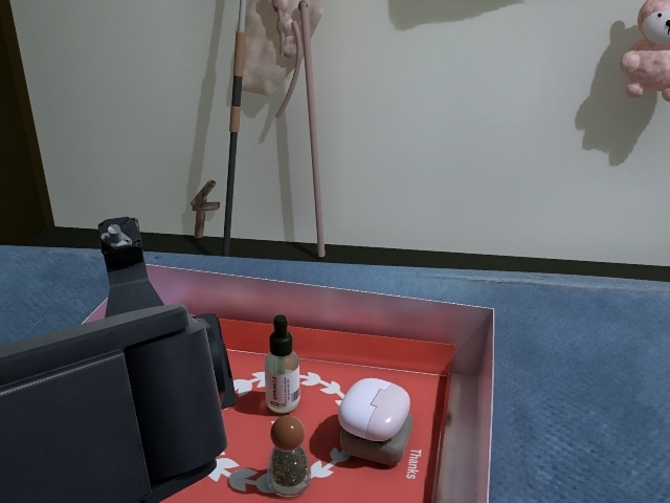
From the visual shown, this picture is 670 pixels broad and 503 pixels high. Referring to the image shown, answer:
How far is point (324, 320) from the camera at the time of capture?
0.60m

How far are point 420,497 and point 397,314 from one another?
15.8cm

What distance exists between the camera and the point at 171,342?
295mm

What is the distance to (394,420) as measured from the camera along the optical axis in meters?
0.49

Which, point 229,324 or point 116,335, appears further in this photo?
point 229,324

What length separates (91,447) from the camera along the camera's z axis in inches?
10.27

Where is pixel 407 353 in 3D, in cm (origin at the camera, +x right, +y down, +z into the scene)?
(6.3, 8.8, 59.3)

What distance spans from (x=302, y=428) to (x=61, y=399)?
0.23m

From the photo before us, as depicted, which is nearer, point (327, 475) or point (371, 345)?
point (327, 475)

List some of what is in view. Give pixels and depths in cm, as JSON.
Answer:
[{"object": "small glass bottle", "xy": [278, 369], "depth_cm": 52.5}, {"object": "white earbud case", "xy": [384, 411], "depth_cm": 49.0}, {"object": "speckled glass container", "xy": [293, 481], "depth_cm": 46.8}]

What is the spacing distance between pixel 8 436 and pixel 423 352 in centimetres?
40.0

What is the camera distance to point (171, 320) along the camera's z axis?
304 mm

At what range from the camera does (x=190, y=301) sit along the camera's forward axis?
62.5 cm

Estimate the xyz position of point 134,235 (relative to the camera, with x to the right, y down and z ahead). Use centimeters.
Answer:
(-13.2, -1.1, 45.1)

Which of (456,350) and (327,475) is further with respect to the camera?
(456,350)

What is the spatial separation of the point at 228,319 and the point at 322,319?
88 millimetres

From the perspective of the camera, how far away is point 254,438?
52.7 cm

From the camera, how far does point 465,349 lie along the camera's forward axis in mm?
584
